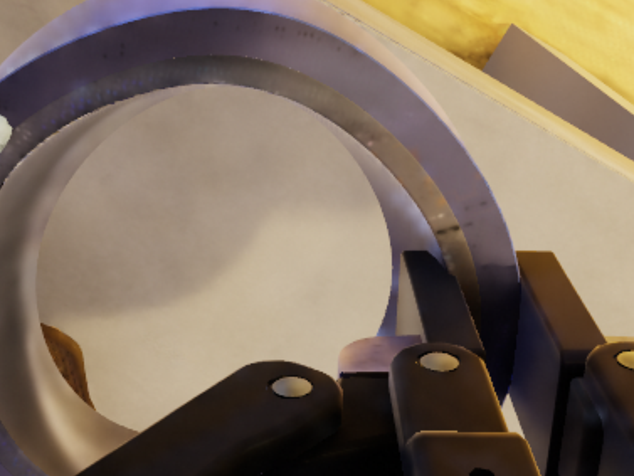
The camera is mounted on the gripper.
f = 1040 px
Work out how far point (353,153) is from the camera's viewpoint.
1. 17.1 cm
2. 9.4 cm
1

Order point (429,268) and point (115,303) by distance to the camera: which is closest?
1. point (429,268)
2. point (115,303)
1

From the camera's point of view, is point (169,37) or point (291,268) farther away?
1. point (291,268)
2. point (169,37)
1

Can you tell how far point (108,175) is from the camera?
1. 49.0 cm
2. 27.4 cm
2

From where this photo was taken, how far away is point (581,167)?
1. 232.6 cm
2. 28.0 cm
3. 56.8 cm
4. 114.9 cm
2

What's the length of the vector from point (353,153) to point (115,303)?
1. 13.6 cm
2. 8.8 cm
1

